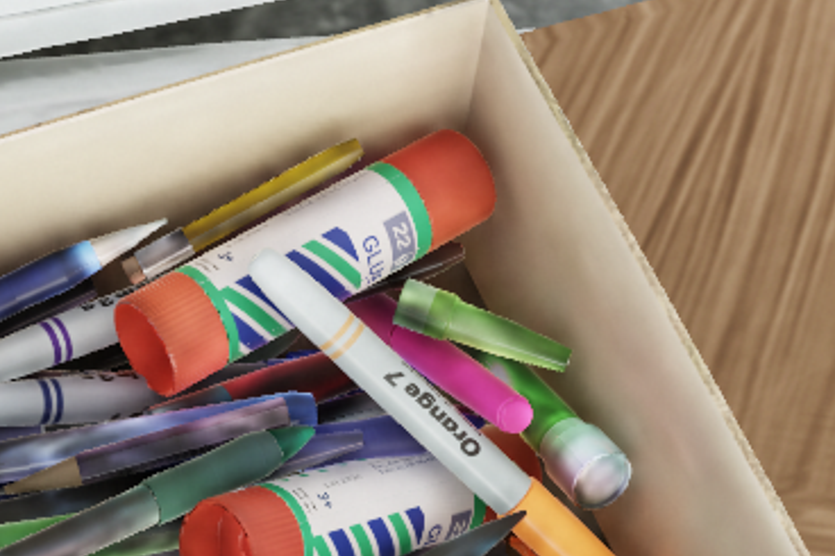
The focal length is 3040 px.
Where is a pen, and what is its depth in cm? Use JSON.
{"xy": [257, 448], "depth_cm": 70.6}
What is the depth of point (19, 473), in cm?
71.1
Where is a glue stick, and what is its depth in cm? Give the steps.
Position in the image: (189, 312)
Edge pixels: (127, 358), (485, 159)
Apparent span = √((485 - 127)² + (358 - 159)²) = 410 px
Actual span ≈ 10.3 cm
Distance = focal length × actual span / apparent span = 3040 × 10.3 / 410 = 76.4 cm
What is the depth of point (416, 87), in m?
0.756
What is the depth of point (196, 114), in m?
0.727
